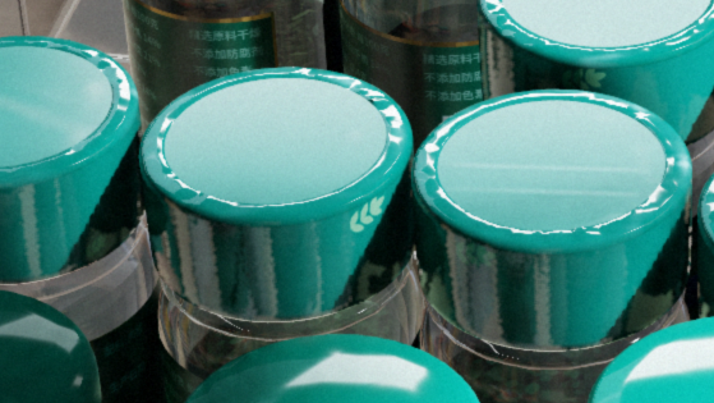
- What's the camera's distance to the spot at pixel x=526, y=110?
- It's 465 mm away.
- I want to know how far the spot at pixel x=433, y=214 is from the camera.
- Depth: 445 mm.
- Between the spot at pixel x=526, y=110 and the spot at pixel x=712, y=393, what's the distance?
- Straight line: 78 mm.
